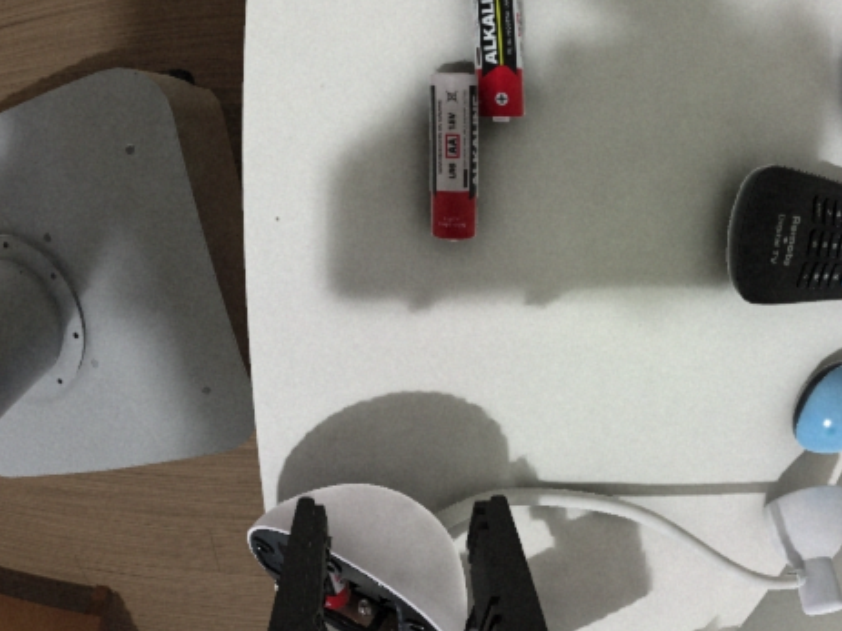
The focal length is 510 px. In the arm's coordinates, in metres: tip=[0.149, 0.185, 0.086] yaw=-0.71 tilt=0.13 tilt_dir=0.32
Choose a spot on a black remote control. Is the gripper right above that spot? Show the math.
Black remote control: at (808, 242)
Spot straight below the gripper: (378, 365)
Gap right in the image ≈ 0.162 m
Gap up in the image ≈ 0.054 m
Image right, in the arm's axes = (cos(yaw), sin(yaw)) = (cos(-0.71), sin(-0.71)) = (0.758, -0.652)
Image up, in the arm's axes = (-sin(yaw), cos(yaw)) = (0.652, 0.758)
Move = gap right × image right + gap up × image up = 0.162 × (0.758, -0.652) + 0.054 × (0.652, 0.758) = (0.158, -0.065) m
Target = tip + move = (0.149, 0.185) + (0.158, -0.065) = (0.307, 0.120) m
Distance to move = √(0.158² + (-0.065)²) = 0.171 m
Lined up (within 0.02 m)? 0.171 ≥ 0.02, so no
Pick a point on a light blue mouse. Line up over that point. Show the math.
Light blue mouse: at (839, 411)
Spot straight below the gripper: (378, 365)
Gap right in the image ≈ 0.228 m
Gap up in the image ≈ -0.028 m
Image right, in the arm's axes = (cos(yaw), sin(yaw)) = (cos(-0.71), sin(-0.71)) = (0.758, -0.652)
Image up, in the arm's axes = (-sin(yaw), cos(yaw)) = (0.652, 0.758)
Move = gap right × image right + gap up × image up = 0.228 × (0.758, -0.652) + (-0.028) × (0.652, 0.758) = (0.155, -0.170) m
Target = tip + move = (0.149, 0.185) + (0.155, -0.170) = (0.304, 0.015) m
Distance to move = √(0.155² + (-0.170)²) = 0.230 m
Already lined up (within 0.02 m)? 0.230 ≥ 0.02, so no
